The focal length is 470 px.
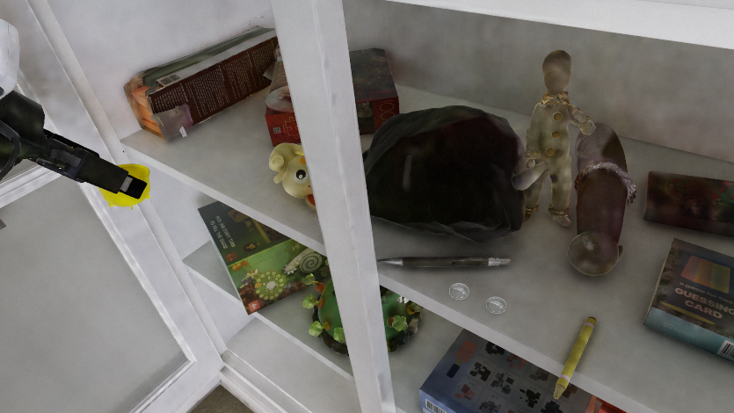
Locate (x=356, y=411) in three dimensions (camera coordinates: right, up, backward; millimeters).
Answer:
(-22, -435, -980)

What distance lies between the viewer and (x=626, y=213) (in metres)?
0.533

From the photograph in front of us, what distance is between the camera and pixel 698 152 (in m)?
0.606

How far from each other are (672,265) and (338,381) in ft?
2.561

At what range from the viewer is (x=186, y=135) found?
31.05 inches

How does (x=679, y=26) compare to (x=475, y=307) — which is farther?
(x=475, y=307)

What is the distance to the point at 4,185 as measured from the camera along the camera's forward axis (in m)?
0.659

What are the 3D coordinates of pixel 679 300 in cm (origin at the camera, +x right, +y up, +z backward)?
(27.2, -8.2, -39.9)

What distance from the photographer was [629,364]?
0.387 m

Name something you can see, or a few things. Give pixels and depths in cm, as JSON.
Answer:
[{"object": "beige figurine", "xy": [551, 118], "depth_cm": 45.7}, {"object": "reddish-brown ornament", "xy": [602, 155], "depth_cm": 53.0}]

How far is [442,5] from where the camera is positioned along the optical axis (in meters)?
0.253

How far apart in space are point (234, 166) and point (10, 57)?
33.8 centimetres

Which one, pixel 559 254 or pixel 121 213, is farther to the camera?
pixel 121 213

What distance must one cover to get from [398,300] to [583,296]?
0.607 ft

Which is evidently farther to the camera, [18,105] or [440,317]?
[440,317]

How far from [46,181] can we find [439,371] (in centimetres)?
63.2

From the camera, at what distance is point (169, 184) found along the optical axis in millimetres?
899

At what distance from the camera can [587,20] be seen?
0.212 m
